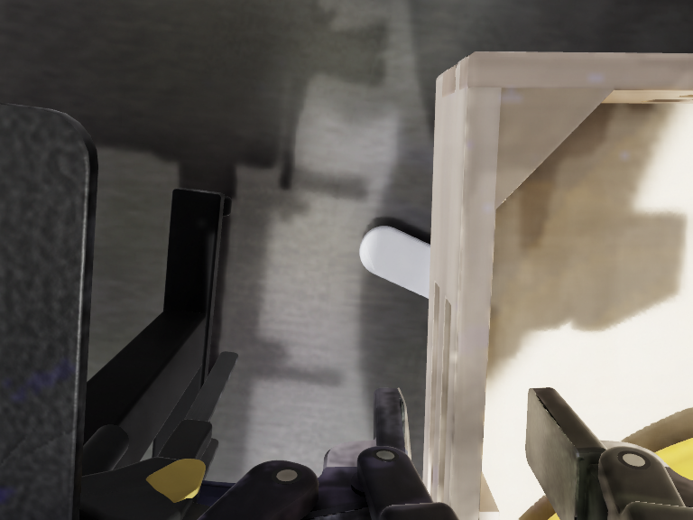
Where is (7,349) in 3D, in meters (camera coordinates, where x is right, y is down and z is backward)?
(-0.112, 0.030, -0.198)

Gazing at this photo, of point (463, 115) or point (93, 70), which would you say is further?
point (93, 70)

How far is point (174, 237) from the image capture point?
83.3 centimetres

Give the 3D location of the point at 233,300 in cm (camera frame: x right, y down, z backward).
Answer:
(-18.6, 6.6, -98.1)

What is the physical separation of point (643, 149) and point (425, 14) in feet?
2.54

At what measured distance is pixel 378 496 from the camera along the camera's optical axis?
0.344 feet

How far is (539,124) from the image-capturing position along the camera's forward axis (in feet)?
0.49

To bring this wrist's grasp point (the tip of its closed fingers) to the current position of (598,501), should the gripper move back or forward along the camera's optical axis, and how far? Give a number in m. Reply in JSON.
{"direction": "back", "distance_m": 0.044}

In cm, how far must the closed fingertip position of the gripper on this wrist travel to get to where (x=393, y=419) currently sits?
3.2

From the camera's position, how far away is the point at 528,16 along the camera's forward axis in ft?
2.95

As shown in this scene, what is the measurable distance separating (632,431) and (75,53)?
93.4 cm

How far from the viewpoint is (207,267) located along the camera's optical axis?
2.761 feet

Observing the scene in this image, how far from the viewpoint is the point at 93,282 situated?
38.30 inches

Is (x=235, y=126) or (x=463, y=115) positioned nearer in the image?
(x=463, y=115)

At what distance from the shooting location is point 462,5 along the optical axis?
89.5 cm

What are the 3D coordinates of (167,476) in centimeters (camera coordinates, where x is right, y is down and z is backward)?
(-8.7, 10.5, -29.0)

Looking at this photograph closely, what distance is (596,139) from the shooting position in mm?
197

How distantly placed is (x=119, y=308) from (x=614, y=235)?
91.1 centimetres

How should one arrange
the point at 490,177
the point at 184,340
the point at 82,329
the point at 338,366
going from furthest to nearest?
the point at 338,366 > the point at 184,340 > the point at 82,329 > the point at 490,177

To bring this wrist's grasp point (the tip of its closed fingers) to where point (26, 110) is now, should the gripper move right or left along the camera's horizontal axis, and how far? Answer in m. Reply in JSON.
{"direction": "left", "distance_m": 0.130}

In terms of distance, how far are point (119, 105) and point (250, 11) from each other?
0.807 feet

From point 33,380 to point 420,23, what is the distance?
832 mm

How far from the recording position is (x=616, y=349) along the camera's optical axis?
0.21 meters

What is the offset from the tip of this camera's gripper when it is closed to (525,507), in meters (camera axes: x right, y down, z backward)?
(0.035, 0.048, -0.057)

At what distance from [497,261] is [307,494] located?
4.73 inches

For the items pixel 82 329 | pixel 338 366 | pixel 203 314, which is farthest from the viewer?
pixel 338 366
